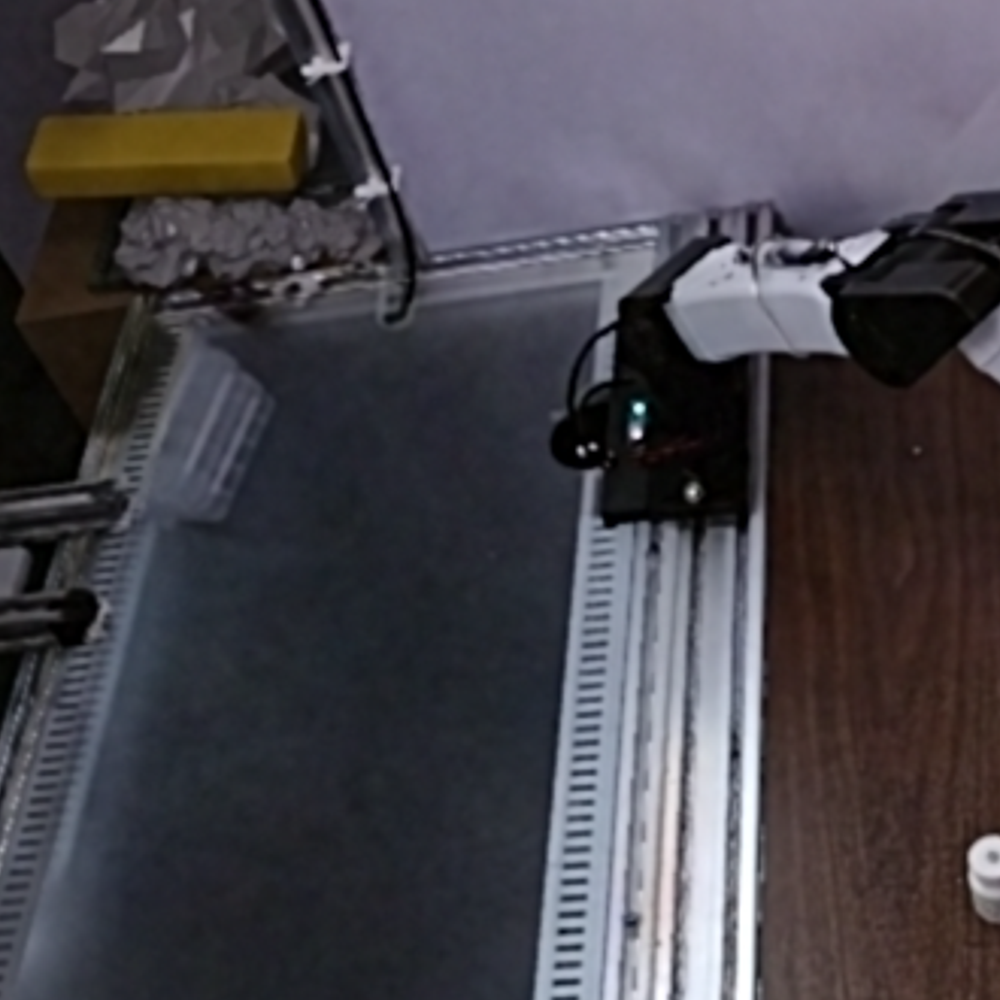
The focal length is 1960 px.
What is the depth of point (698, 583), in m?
1.305
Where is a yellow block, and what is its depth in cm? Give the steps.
Pixel: (101, 143)
Endpoints: (27, 157), (305, 149)
Apparent size = sqrt((305 - 27)**2 + (157 - 149)**2) = 278 px
Actual size ~ 23.3 cm
Depth = focal length * actual size / apparent size = 1960 * 23.3 / 278 = 164.3 cm
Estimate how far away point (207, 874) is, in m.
1.258
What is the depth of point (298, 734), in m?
1.308
